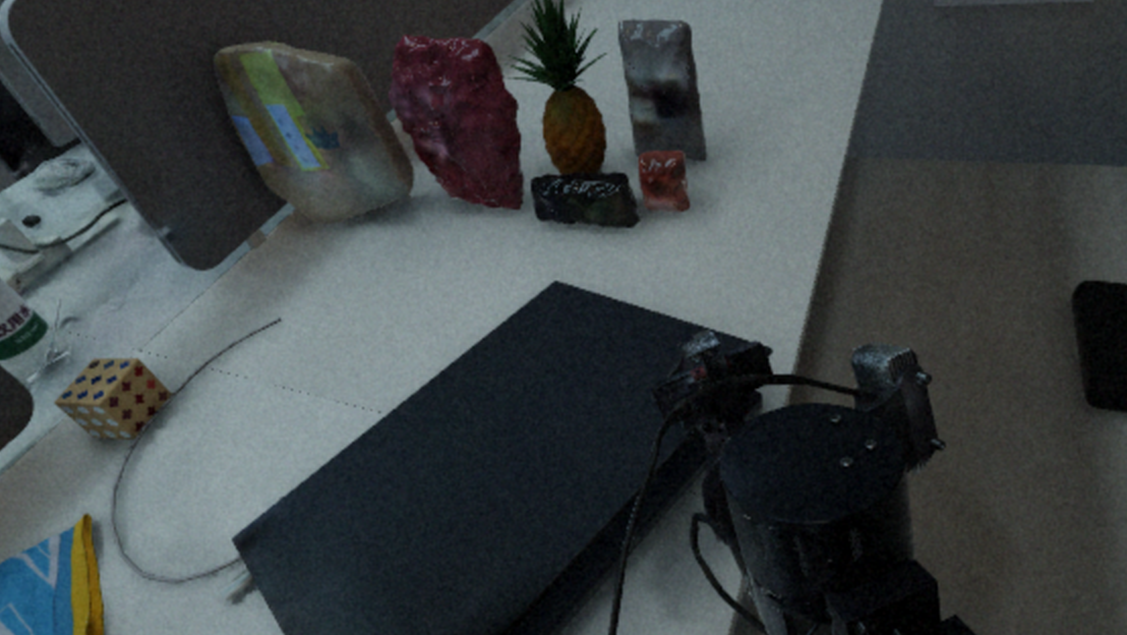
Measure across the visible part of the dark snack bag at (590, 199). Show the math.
Actual span ≈ 12.4 cm
Endpoints: (532, 199), (636, 199)
Span in pixels = 636 − 532 = 104 px
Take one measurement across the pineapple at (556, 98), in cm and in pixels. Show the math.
Actual span ≈ 17.9 cm
Endpoints: (556, 4), (556, 168)
Span in pixels = 168 − 4 = 164 px
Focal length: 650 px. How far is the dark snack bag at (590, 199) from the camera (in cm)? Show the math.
Distance = focal length × actual span / span in pixels = 650 × 12.4 / 104 = 77.5 cm
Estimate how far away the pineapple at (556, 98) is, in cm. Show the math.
Distance = focal length × actual span / span in pixels = 650 × 17.9 / 164 = 70.9 cm
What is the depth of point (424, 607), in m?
0.396
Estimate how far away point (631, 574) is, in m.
0.451
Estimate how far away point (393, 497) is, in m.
0.482
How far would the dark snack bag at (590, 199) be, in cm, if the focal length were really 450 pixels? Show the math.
Distance = focal length × actual span / span in pixels = 450 × 12.4 / 104 = 53.7 cm
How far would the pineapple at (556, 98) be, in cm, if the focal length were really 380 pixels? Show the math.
Distance = focal length × actual span / span in pixels = 380 × 17.9 / 164 = 41.5 cm
